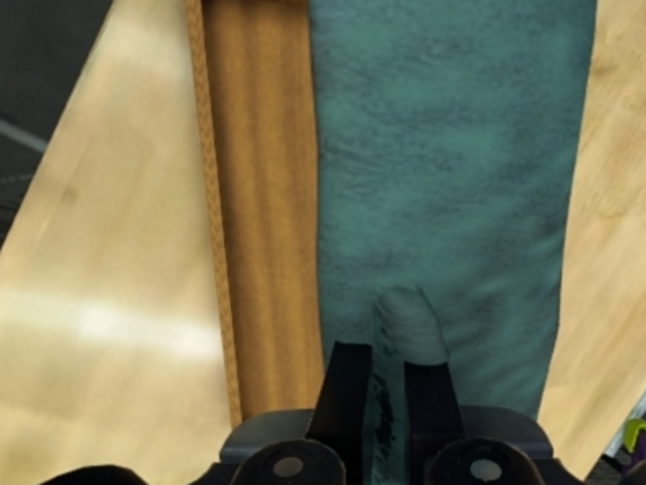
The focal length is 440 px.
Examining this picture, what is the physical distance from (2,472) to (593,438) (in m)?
0.546

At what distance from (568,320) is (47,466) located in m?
0.455

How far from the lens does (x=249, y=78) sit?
312 millimetres

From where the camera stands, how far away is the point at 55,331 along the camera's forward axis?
12.91 inches

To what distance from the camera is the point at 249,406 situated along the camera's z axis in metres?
0.351

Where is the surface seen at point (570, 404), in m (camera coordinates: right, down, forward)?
(0.270, 0.177, 0.420)

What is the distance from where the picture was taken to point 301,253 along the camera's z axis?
33.6cm

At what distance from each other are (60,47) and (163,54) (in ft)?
1.556

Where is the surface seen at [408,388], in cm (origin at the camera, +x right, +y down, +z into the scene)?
(1.3, 2.2, 6.3)

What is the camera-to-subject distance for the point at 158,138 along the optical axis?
1.041ft

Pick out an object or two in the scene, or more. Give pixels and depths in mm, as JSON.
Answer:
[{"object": "wooden tray wall", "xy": [205, 112], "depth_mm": 295}]

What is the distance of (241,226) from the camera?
0.326 meters

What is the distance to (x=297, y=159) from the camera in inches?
12.78

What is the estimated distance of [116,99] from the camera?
31.0 centimetres
